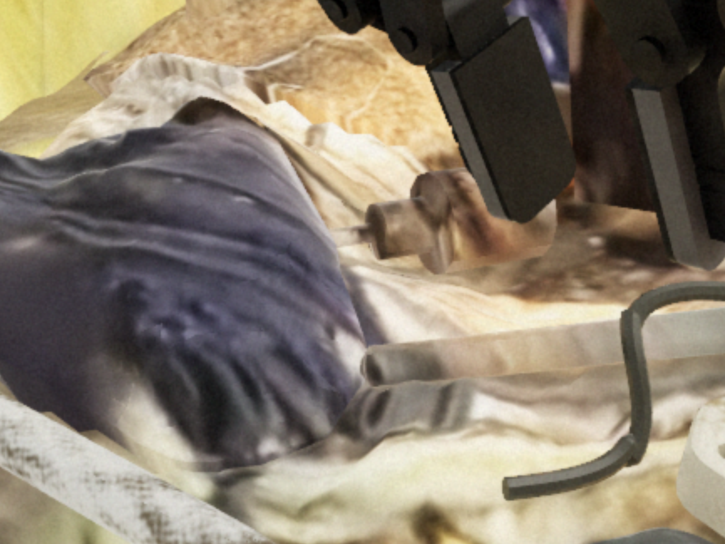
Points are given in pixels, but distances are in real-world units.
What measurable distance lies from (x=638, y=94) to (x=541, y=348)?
6.60 inches

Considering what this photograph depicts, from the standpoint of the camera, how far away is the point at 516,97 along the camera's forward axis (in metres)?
0.175

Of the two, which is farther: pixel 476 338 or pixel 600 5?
pixel 476 338

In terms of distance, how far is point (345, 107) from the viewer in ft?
1.526

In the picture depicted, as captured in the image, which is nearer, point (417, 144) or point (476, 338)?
point (476, 338)

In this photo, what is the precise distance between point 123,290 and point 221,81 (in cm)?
22.1

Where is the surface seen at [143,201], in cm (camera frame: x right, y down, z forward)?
(-7.6, -2.5, 32.4)

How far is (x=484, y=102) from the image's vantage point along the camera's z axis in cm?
17.1

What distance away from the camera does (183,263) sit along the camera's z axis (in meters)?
0.300

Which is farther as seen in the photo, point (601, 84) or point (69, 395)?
point (601, 84)

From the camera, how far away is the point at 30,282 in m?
0.305

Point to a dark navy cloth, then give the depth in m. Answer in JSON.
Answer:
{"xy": [196, 320], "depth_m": 0.288}

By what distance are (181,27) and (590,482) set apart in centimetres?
38.6

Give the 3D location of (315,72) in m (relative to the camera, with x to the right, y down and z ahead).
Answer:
(-0.025, -0.108, 0.489)

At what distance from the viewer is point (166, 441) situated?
0.901 feet

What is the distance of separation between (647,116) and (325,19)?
1.331ft

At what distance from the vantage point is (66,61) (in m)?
0.521

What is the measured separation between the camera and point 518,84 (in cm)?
17.5
